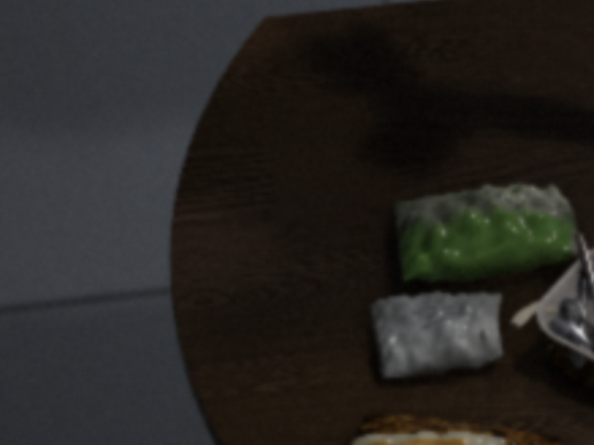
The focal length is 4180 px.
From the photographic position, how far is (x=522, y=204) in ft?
14.41

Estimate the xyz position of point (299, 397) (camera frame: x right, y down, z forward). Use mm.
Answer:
(3, 179, 4294)

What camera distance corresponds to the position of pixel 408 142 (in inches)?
178.80

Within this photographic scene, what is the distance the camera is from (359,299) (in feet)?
14.39

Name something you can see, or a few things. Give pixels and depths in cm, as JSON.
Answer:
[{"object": "white packet", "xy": [438, 329], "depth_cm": 430.2}, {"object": "green white package", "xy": [440, 242], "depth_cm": 437.5}]

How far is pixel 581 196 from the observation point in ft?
14.70

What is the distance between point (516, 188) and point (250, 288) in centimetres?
30.1

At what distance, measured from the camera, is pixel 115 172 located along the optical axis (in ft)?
18.17

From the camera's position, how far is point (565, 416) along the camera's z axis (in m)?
4.27

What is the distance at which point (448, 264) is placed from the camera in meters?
4.37

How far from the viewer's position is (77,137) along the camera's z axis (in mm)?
5586

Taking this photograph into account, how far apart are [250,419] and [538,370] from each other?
0.30 metres

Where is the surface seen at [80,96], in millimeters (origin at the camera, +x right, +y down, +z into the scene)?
(-292, -170, 5638)

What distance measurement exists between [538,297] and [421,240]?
13.6 cm
